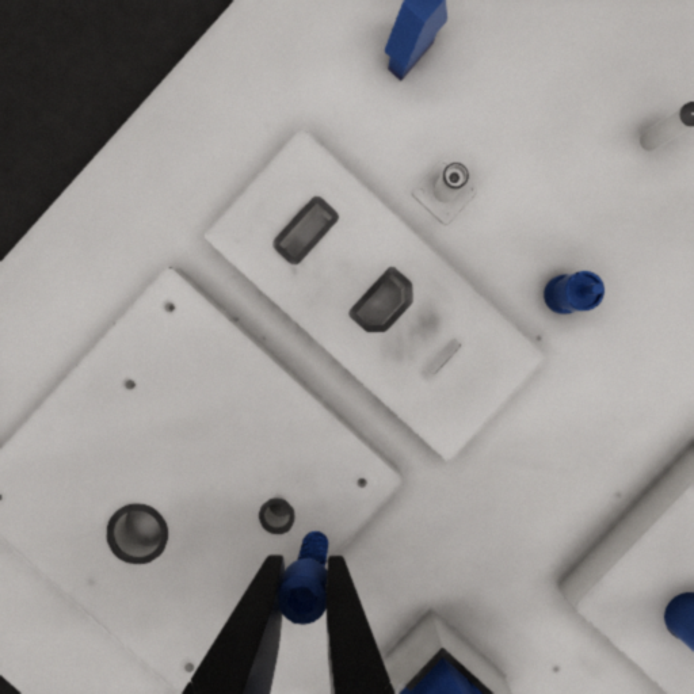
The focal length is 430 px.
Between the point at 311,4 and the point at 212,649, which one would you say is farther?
the point at 311,4

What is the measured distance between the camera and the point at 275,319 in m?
0.158

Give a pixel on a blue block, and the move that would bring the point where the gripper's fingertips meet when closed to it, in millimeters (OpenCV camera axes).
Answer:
(407, 50), offset (31, -155, 21)

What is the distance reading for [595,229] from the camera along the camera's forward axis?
0.515 ft

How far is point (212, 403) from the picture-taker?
15.0 cm

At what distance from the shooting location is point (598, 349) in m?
0.158

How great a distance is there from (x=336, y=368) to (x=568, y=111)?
0.409 ft

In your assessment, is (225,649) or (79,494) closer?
(225,649)

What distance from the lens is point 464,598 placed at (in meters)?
0.161

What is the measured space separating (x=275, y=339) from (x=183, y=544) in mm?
79

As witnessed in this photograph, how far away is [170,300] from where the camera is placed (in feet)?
0.486

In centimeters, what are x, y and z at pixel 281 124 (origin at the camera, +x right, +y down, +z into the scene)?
(-2.4, -8.0, 15.5)

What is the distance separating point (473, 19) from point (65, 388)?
0.194m

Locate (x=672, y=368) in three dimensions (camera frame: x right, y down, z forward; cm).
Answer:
(12.0, 0.8, 15.9)

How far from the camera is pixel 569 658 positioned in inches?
6.40

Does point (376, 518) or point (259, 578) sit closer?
point (259, 578)

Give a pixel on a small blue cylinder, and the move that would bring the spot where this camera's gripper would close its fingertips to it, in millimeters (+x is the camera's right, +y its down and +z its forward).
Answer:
(304,607), offset (1, 6, -8)

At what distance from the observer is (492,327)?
0.149m

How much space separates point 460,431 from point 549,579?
0.226ft
